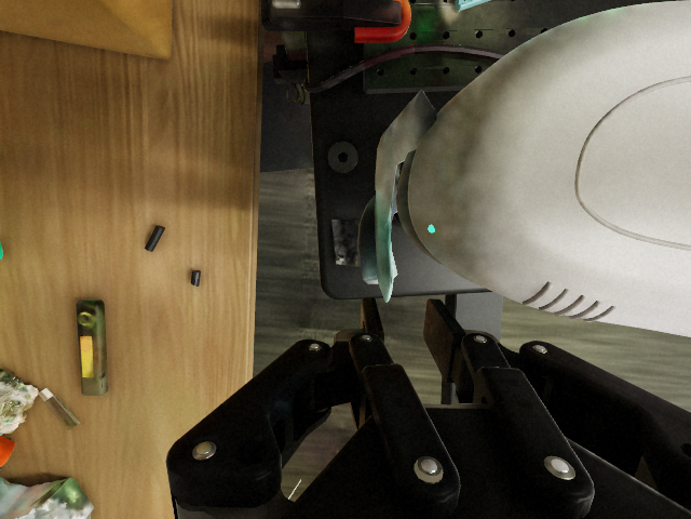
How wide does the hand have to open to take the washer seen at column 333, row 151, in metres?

0.025 metres

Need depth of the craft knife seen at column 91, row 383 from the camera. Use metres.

0.381 metres

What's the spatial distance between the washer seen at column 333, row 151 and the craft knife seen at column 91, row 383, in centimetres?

36.8 centimetres

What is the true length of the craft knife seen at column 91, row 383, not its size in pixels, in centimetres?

11.0 centimetres

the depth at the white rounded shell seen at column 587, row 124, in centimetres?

9.1 centimetres

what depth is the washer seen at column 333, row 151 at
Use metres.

0.280 metres

